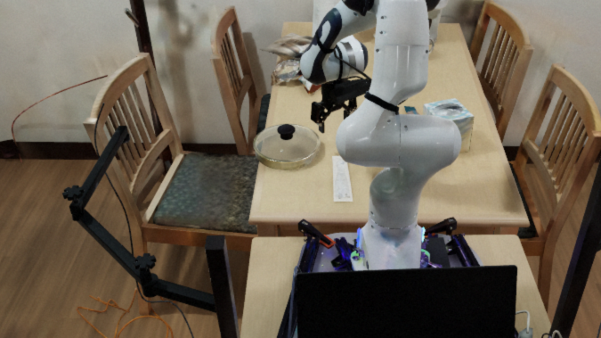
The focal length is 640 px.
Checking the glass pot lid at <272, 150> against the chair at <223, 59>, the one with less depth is the glass pot lid.
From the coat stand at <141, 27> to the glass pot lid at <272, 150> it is 0.94 meters.
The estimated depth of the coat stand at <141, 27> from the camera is 2.50 meters.
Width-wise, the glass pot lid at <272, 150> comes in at 0.20 meters.
